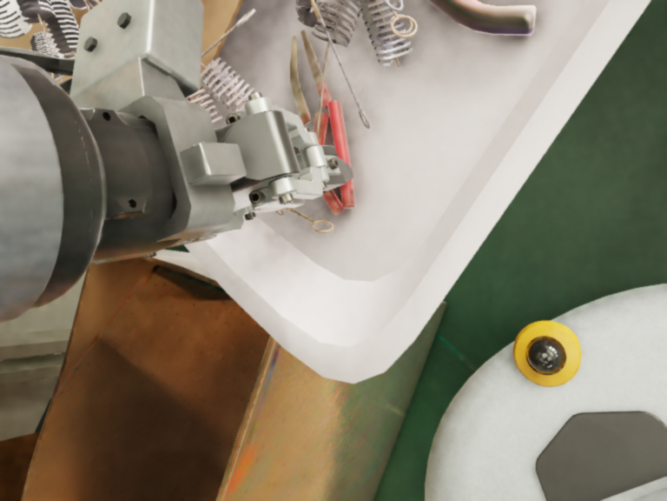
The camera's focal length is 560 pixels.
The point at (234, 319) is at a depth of 965 millimeters.
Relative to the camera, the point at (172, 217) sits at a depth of 184 millimeters.
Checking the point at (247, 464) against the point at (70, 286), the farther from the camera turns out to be the point at (247, 464).
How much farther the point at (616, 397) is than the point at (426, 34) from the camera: 268 millimeters.
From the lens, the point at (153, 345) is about 834 millimeters away.
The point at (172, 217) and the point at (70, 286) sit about 40 millimeters from each other.
